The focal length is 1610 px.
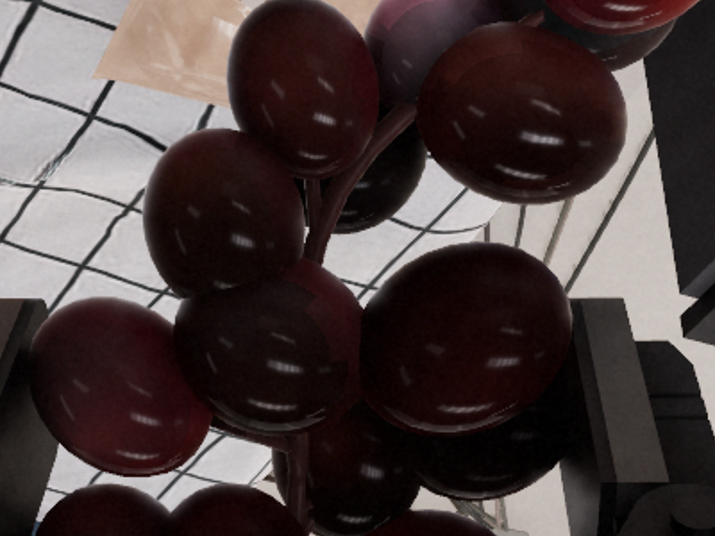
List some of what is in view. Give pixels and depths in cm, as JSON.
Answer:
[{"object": "dark red grapes", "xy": [535, 108], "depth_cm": 17.3}]

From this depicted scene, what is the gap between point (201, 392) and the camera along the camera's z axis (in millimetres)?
174

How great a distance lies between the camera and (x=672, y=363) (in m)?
0.18

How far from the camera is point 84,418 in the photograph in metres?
0.17

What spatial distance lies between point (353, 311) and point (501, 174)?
22 mm

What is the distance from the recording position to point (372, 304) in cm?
17.7

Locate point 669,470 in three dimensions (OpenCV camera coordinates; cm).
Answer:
(3.2, 2.1, 16.4)

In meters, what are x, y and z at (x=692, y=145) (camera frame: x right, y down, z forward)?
(0.155, -0.057, 0.742)

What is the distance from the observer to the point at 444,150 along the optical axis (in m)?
0.18

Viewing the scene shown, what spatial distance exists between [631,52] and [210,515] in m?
0.07

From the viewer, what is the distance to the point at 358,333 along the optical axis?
177 mm

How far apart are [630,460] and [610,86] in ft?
0.14

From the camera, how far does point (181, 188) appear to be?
0.17 m

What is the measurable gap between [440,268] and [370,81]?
0.02 m

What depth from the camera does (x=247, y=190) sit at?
0.17 metres
